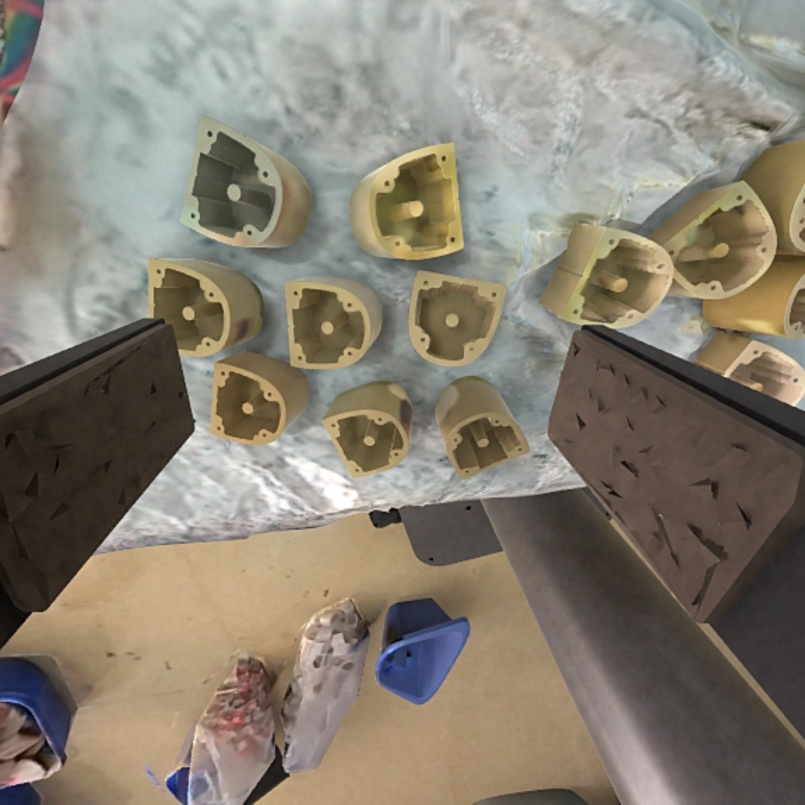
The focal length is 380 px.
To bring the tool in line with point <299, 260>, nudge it left.
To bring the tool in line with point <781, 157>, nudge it right.
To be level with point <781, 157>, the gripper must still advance 15.3 centimetres.
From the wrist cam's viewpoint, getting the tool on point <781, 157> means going up.
